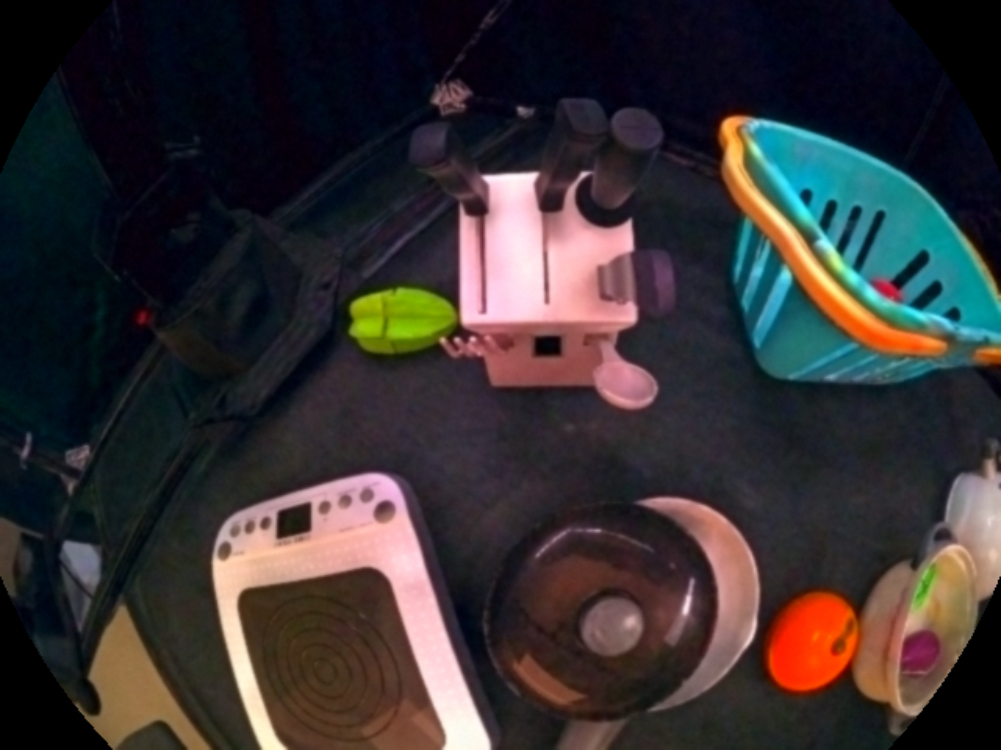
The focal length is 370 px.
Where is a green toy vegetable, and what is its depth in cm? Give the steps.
Location: (418, 314)
Edges: (387, 320), (458, 320)
Size in the image = 458 - 387 = 71 px
Physical size ≈ 4.8 cm
Distance from the camera = focal length · physical size / size in the image = 370 · 4.8 / 71 = 25.0 cm
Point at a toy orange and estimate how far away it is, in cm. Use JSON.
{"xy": [803, 663], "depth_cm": 10.0}
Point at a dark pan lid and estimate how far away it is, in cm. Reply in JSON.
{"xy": [624, 577], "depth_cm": 14.2}
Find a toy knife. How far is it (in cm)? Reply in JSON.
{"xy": [449, 164], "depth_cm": 8.7}
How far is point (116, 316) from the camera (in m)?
0.256
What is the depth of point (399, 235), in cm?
33.1
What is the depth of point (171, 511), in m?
0.223
